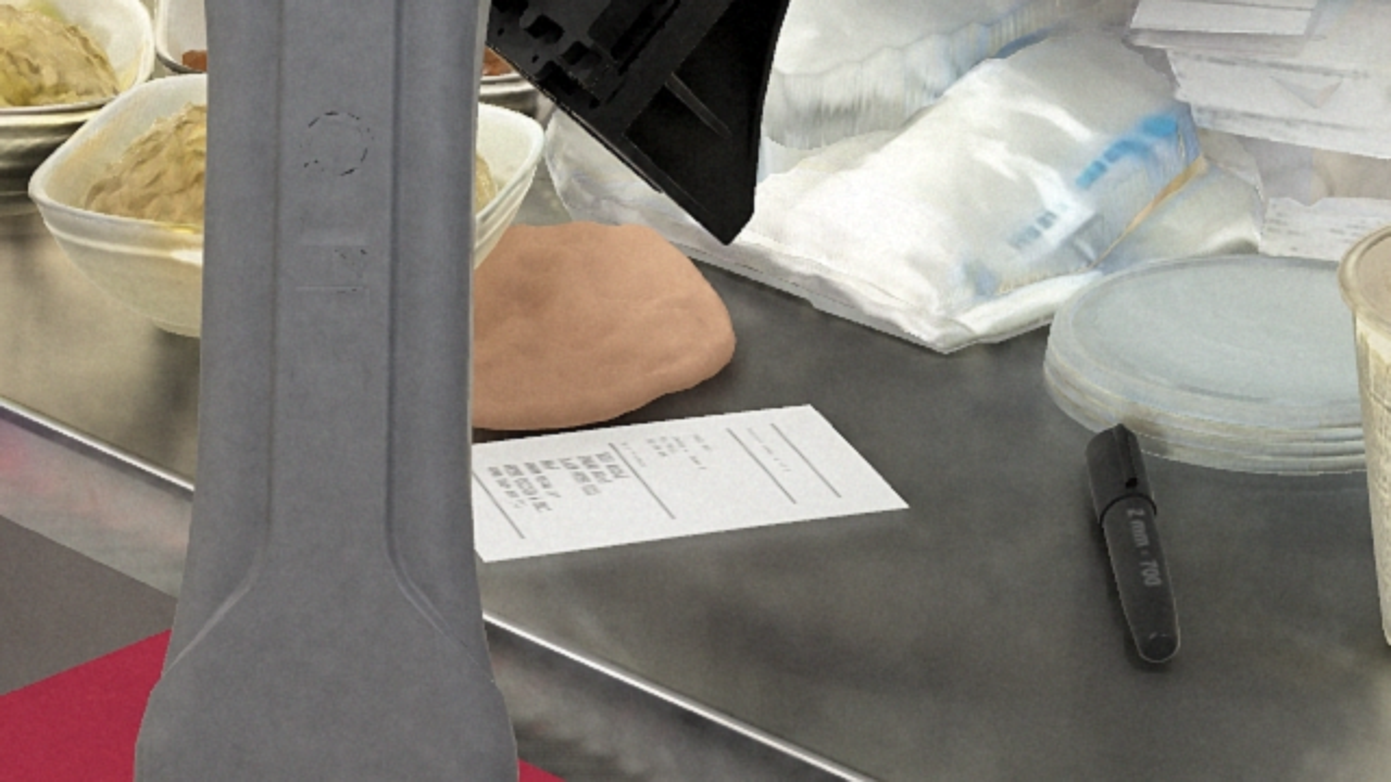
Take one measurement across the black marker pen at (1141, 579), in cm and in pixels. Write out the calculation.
Physical size ≈ 1.5 cm
Endpoints: (1117, 586), (1169, 573)
Apparent size = sqrt((1169 - 1117)^2 + (586 - 573)^2) = 54 px
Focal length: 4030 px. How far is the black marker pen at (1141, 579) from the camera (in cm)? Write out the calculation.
Depth = focal length * physical size / apparent size = 4030 * 1.5 / 54 = 111.9 cm
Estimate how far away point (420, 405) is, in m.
0.697
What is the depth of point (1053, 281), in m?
1.325
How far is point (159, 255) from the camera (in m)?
1.252
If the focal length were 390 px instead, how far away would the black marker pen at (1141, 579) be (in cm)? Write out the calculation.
Depth = focal length * physical size / apparent size = 390 * 1.5 / 54 = 10.8 cm
